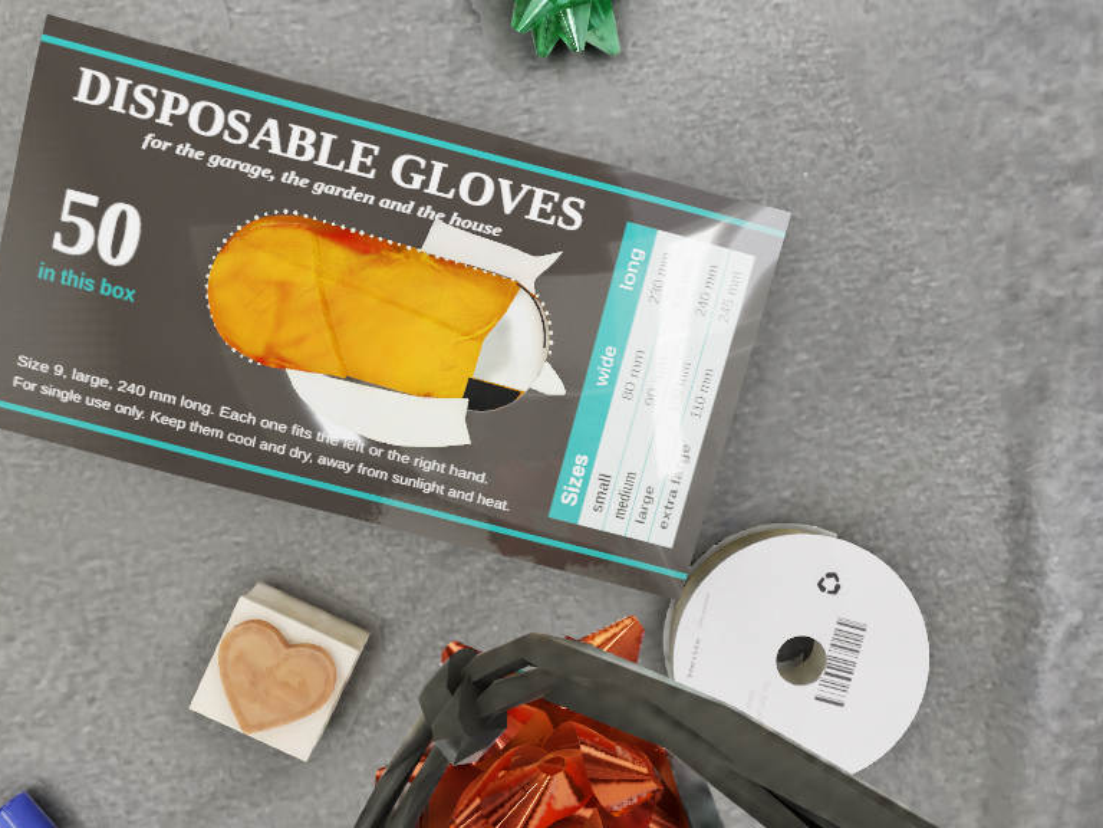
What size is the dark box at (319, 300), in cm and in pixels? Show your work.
Physical size ~ 23.8 cm
Edges: (6, 217), (734, 411)
Size in pixels = sqrt((734 - 6)**2 + (411 - 217)**2) = 753 px
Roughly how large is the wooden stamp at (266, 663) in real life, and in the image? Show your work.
Physical size ~ 5.0 cm
Edges: (220, 642), (338, 697)
Size in pixels = sqrt((338 - 220)**2 + (697 - 642)**2) = 130 px
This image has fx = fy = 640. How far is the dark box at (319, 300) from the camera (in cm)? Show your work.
Distance from the camera = focal length * physical size / size in pixels = 640 * 23.8 / 753 = 20.2 cm
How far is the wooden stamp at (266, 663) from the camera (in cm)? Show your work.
Distance from the camera = focal length * physical size / size in pixels = 640 * 5.0 / 130 = 24.6 cm
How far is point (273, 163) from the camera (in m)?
0.200
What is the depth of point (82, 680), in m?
0.271
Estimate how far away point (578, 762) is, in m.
0.120
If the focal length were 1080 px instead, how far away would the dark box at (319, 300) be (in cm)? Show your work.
Distance from the camera = focal length * physical size / size in pixels = 1080 * 23.8 / 753 = 34.1 cm
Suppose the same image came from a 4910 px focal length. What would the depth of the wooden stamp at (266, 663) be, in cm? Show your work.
Distance from the camera = focal length * physical size / size in pixels = 4910 * 5.0 / 130 = 188.8 cm
